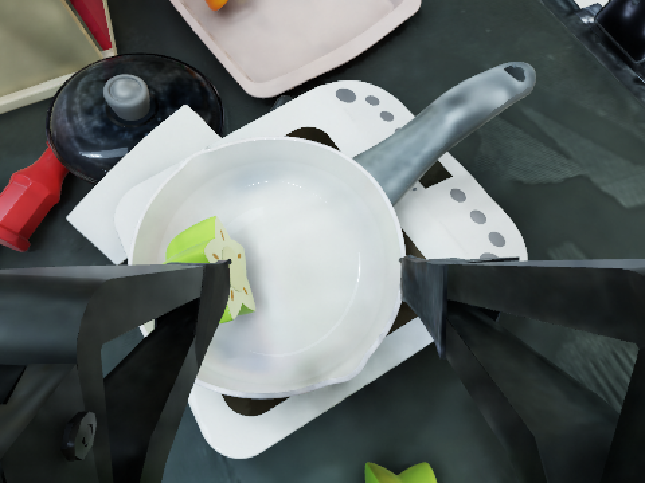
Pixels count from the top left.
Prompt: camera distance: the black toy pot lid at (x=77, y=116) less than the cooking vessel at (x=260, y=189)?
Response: no

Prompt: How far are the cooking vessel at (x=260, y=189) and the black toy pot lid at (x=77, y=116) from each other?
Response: 5.5 in

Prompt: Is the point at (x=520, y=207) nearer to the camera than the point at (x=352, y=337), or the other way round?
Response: the point at (x=352, y=337)

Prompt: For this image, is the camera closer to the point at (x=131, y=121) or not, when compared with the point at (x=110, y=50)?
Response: yes

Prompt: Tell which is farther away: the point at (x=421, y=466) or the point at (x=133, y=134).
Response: the point at (x=133, y=134)

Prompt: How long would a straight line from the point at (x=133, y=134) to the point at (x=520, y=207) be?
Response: 9.4 in

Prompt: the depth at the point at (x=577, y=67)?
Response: 10.4 in

